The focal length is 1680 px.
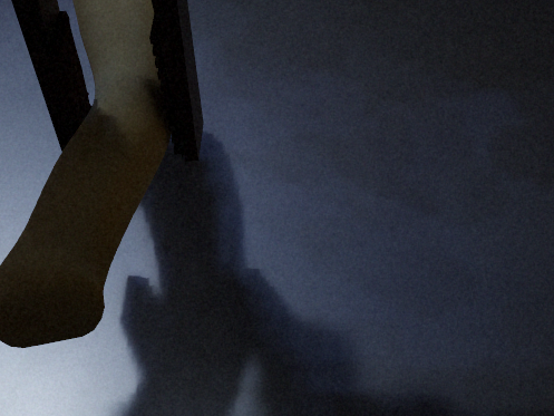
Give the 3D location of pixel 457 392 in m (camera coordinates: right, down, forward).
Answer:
(0.050, 0.051, 0.465)

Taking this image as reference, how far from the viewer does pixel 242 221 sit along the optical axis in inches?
21.30

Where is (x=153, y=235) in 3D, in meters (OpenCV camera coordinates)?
(-0.040, 0.009, 0.540)

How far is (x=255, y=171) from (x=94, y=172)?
108 mm

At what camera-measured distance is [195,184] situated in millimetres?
561

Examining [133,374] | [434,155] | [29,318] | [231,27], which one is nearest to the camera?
[29,318]

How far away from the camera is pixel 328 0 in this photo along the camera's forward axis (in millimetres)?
652

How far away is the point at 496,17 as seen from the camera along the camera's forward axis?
0.628 meters

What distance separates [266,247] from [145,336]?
0.053m

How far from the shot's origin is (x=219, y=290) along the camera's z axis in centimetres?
51.4

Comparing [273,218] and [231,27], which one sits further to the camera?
[231,27]

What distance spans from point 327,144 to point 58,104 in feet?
0.361

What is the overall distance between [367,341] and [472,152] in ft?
0.327

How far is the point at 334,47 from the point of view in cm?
62.3

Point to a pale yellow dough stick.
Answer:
[109, 15]

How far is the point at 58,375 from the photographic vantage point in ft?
1.607

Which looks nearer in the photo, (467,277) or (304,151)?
(467,277)

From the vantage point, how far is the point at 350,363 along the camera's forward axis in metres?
0.480
